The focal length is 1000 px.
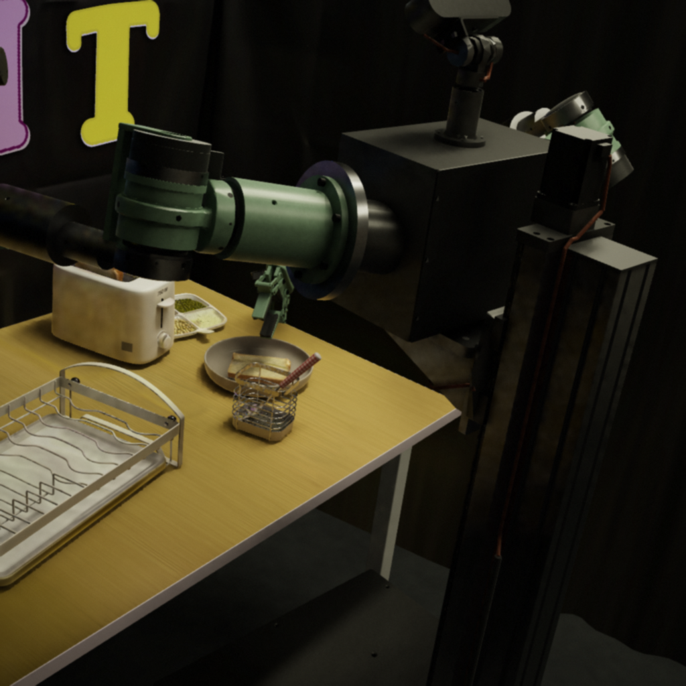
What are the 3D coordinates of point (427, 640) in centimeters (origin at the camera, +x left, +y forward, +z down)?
(-15.7, 187.3, 55.4)

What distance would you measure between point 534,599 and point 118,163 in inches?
30.17

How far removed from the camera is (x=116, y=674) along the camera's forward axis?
220.5cm

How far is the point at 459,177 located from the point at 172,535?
68.2 cm

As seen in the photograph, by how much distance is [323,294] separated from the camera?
1.188 meters

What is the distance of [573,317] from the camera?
118.3 cm

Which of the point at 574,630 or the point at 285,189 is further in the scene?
the point at 574,630

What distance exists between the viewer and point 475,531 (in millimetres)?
1337

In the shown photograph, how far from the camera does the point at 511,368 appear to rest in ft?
4.034

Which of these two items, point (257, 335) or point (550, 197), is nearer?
point (550, 197)

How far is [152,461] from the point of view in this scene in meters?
1.622

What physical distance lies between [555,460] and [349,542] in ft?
5.070

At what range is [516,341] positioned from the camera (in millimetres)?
1214

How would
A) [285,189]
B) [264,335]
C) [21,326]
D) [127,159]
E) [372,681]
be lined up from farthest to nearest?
[21,326], [264,335], [372,681], [285,189], [127,159]

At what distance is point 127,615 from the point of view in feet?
4.344

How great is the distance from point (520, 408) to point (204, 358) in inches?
32.46

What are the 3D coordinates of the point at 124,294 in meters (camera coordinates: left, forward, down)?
(0.403, 1.856, -0.090)
